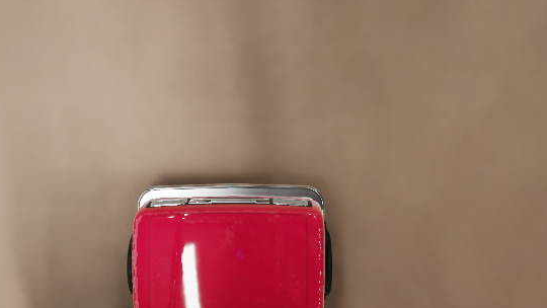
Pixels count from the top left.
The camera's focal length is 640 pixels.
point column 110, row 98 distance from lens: 16 centimetres
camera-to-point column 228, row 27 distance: 16 centimetres
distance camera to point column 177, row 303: 14 centimetres
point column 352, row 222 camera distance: 17 centimetres
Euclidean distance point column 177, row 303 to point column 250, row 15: 7 centimetres
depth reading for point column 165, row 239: 14 centimetres
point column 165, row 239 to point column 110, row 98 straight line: 4 centimetres
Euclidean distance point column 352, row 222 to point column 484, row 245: 4 centimetres
